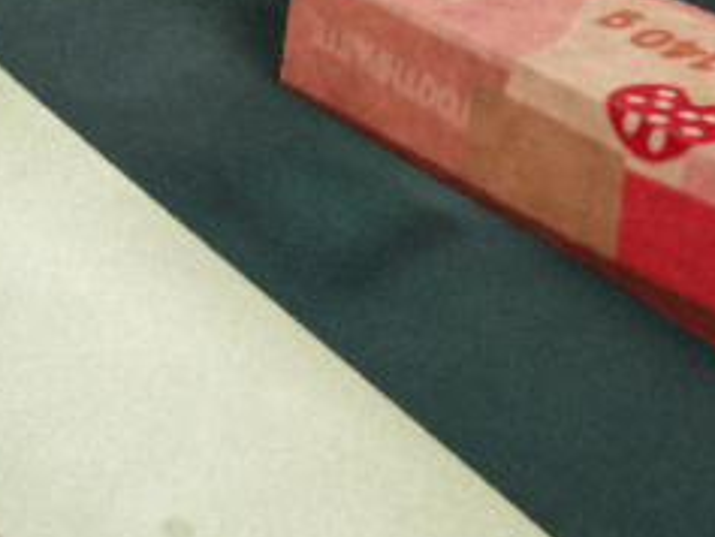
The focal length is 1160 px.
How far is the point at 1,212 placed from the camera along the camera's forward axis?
0.474ft

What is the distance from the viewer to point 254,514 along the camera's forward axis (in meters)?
0.108

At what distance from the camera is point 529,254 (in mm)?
213

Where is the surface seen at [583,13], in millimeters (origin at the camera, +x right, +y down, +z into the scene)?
(43, -49, 223)

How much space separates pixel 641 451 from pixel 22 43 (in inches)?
6.92

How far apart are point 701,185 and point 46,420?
11.3 cm

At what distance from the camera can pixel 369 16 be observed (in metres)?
0.231

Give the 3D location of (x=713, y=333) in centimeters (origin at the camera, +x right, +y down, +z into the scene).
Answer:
(5.6, 1.0, 19.3)

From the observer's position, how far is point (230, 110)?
9.86 inches

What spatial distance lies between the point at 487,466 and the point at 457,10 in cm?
9.3

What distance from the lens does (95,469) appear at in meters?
0.111

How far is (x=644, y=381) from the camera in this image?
18.7cm

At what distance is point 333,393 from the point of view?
0.399ft

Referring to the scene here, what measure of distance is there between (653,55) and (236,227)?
0.081 meters

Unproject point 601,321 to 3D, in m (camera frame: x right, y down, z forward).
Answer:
(0.040, 0.008, 0.198)

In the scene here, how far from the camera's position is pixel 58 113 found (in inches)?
9.64
